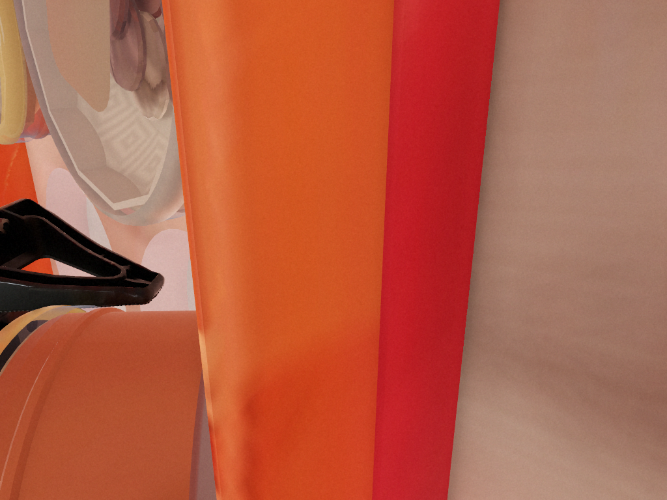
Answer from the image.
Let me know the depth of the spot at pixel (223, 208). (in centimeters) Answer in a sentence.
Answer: The range from the camera to the spot at pixel (223, 208) is 9.7 centimeters.
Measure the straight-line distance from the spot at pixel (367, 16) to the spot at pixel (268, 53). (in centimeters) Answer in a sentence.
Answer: The direct distance between the spot at pixel (367, 16) and the spot at pixel (268, 53) works out to 2.6 centimeters.
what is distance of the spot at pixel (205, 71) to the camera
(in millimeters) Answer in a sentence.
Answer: Along the camera's viewing axis, the spot at pixel (205, 71) is 87 millimeters out.
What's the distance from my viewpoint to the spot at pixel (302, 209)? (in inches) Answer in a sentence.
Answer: The range from the camera to the spot at pixel (302, 209) is 4.4 inches.
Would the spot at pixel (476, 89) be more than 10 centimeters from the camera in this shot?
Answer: Yes
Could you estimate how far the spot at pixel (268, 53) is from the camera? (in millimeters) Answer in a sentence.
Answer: The distance between the lens and the spot at pixel (268, 53) is 95 millimeters.
